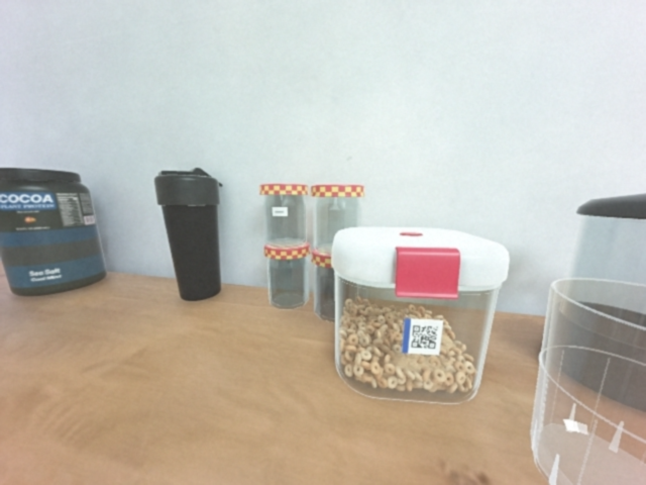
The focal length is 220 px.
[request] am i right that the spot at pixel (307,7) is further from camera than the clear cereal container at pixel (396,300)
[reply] Yes.
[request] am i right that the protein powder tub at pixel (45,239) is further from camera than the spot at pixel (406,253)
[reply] Yes.
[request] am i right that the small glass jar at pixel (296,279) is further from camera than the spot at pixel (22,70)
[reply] No.
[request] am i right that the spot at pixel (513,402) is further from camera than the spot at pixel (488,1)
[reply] No.
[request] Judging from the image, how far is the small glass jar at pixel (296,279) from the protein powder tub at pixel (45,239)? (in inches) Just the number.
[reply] 18.2
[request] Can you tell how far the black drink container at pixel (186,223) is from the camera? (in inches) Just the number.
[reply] 13.9
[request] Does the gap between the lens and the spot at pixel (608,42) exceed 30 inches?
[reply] No.
